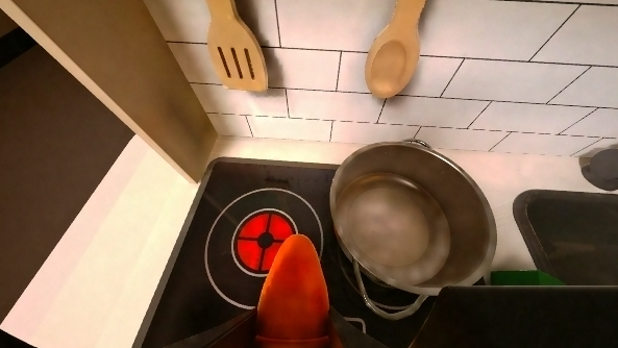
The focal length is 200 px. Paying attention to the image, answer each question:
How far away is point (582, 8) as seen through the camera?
0.408 ft

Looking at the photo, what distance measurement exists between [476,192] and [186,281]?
0.248 metres

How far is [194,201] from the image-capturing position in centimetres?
21.3

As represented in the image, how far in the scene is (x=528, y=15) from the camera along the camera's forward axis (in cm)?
13.0

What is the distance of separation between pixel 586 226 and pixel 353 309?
1.049 feet

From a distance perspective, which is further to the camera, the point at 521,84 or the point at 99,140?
the point at 99,140

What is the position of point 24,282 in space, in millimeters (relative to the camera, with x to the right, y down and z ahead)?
(-910, 348, 685)

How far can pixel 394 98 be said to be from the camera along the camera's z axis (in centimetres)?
19.4

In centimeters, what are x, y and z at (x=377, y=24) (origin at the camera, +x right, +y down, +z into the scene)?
(5.0, -10.8, 14.4)

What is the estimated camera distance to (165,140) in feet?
0.579

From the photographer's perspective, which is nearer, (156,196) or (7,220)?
(156,196)

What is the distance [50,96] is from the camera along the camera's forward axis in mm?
1161

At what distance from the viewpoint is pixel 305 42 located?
159 millimetres

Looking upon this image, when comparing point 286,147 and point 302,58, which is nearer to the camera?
point 302,58

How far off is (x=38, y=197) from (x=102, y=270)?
3.633ft

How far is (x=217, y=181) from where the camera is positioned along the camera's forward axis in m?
0.224

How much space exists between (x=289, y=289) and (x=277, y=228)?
10.4cm
